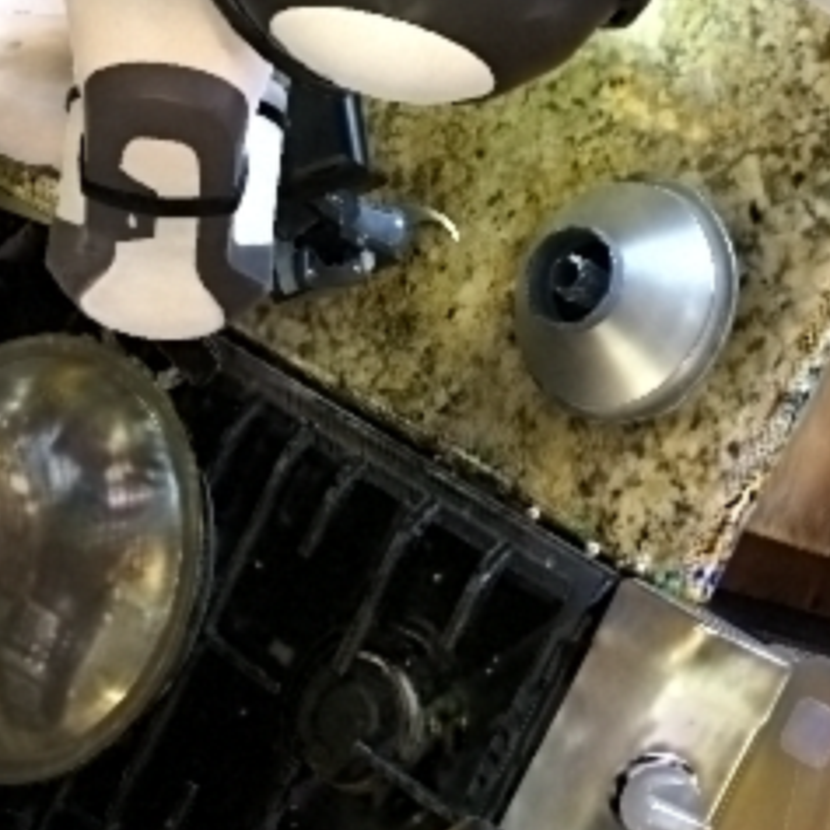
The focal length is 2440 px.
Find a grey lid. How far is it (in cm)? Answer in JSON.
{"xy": [628, 337], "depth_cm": 128.7}
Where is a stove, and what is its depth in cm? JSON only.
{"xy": [253, 379], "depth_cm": 148.3}
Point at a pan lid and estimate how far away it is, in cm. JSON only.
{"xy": [68, 513], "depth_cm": 140.7}
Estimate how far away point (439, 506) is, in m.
1.389
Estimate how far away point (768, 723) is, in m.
1.330
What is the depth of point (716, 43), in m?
1.364
